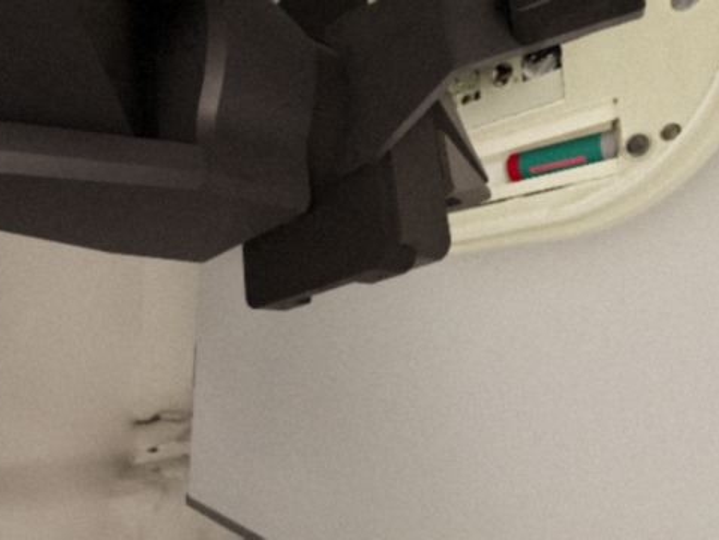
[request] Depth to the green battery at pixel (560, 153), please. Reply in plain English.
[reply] 248 mm from the camera.
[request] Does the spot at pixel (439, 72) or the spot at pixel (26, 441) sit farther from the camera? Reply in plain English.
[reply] The spot at pixel (26, 441), it's more distant.
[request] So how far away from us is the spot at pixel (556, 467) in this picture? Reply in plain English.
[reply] Somewhere near 272 mm.
